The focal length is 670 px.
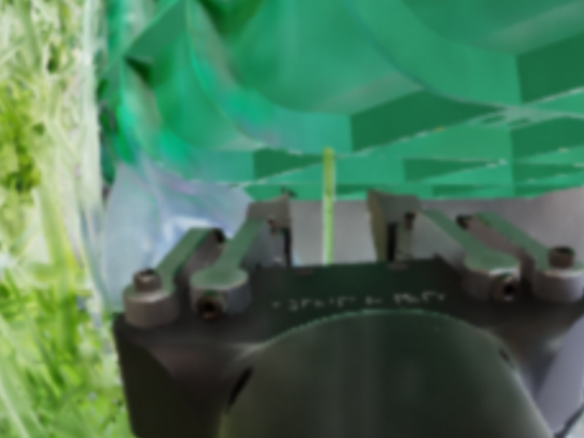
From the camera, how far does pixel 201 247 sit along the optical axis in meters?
0.144

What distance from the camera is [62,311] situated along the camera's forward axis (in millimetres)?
272

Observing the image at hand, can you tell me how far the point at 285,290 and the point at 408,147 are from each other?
0.153 meters

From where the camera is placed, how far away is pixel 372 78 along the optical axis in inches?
8.06

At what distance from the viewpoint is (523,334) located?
11.0 cm

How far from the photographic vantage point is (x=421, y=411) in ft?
0.226

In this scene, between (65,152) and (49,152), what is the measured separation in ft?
0.053

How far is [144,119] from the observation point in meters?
0.297

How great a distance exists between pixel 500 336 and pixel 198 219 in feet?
0.767

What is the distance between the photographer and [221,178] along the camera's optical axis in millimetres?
314

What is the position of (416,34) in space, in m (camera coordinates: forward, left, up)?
(0.165, -0.032, 0.047)

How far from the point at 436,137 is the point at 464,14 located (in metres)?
0.125

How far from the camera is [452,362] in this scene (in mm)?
80

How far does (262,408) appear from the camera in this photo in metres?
0.082

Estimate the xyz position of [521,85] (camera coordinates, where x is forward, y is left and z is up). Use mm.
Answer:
(184, -66, 38)

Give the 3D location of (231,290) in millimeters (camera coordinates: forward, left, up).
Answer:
(120, 11, -13)

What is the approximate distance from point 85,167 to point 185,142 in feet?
0.174
